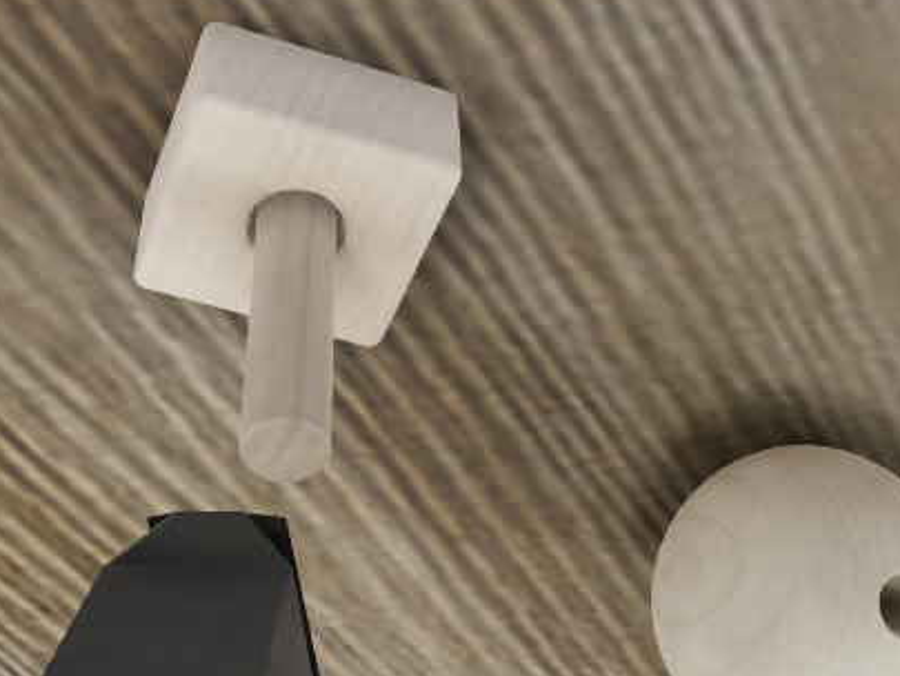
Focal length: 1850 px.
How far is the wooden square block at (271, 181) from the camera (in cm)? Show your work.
Actual span ≈ 3.2 cm
Opposite edges: (162, 148), (434, 231)
Apparent span = √((434 − 162)² + (231 − 148)²) = 284 px
Distance from the camera = focal length × actual span ÷ apparent span = 1850 × 3.2 ÷ 284 = 20.8 cm
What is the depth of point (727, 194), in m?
0.228
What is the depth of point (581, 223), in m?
0.229
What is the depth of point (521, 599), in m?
0.273
